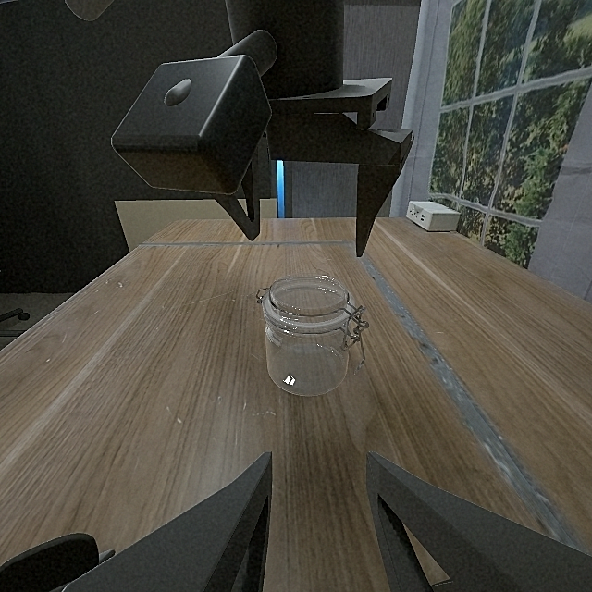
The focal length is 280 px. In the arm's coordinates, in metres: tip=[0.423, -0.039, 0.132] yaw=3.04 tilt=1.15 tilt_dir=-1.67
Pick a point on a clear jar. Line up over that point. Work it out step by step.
Clear jar: pixel (296, 308)
Where the gripper would land: (312, 566)
Offset right in the image ≈ -0.008 m
Offset up in the image ≈ 0.121 m
Image right, in the arm's axes = (cos(yaw), sin(yaw)) = (cos(3.04), sin(3.04)) = (-0.995, 0.101)
Image up, in the arm's axes = (-sin(yaw), cos(yaw)) = (-0.101, -0.995)
Move = offset right × image right + offset up × image up = -0.008 × (-0.995, 0.101) + 0.121 × (-0.101, -0.995) = (-0.004, -0.121) m
Target = tip + move = (0.423, -0.039) + (-0.004, -0.121) = (0.419, -0.160) m
Distance to move = √((-0.004)² + (-0.121)²) = 0.121 m
Lined up before moving (within 0.02 m)? 0.121 ≥ 0.02, so no
